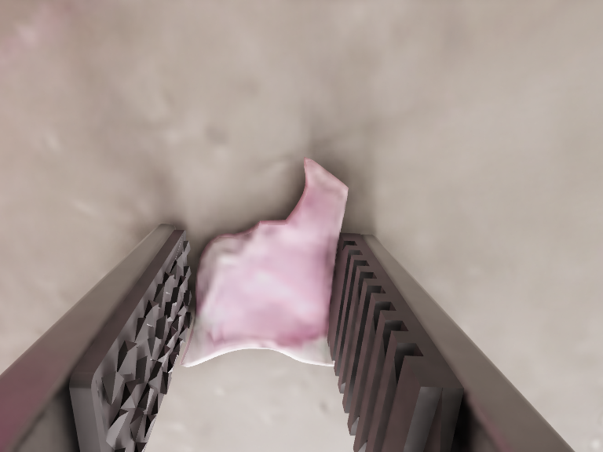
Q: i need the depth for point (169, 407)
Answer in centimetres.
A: About 8.0 cm.
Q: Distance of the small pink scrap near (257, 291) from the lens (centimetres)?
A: About 6.9 cm from the camera.
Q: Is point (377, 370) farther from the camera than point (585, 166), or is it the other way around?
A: It would be point (585, 166).
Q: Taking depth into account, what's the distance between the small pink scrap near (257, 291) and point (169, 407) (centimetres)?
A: approx 4.0 cm
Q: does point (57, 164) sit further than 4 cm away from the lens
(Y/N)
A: Y
